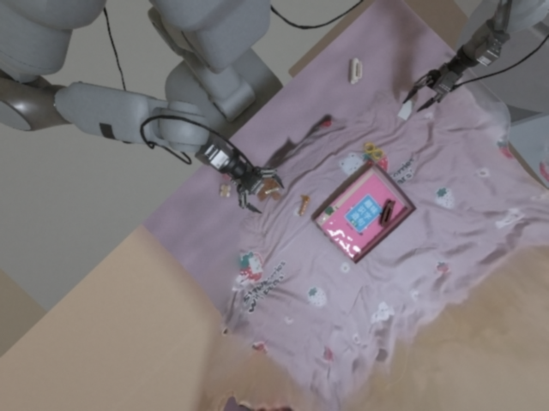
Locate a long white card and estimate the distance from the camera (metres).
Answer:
(404, 116), 0.731 metres

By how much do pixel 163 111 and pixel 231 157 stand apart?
15.3cm

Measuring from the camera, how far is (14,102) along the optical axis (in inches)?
13.90

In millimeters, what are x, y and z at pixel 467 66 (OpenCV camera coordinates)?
(543, -393, 530)

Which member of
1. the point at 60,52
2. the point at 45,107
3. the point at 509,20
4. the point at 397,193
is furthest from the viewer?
the point at 397,193

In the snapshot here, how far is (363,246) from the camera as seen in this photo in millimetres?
749

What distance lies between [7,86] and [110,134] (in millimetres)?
185

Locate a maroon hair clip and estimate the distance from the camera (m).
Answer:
[384,221], 0.730 m

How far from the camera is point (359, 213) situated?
74.4 centimetres

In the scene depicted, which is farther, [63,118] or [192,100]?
[192,100]

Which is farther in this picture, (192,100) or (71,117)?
(192,100)

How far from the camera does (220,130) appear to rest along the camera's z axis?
1045 millimetres

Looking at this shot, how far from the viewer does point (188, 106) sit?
361mm

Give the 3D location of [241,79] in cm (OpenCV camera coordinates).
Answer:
(-16.4, -62.9, 93.4)

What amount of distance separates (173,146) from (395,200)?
2.475 ft

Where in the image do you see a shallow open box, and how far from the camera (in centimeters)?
(381, 238), 72.7 centimeters

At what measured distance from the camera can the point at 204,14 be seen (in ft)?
1.078

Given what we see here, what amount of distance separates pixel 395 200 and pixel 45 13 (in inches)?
37.42

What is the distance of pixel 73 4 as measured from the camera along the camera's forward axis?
0.238 m

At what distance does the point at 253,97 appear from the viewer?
997 millimetres
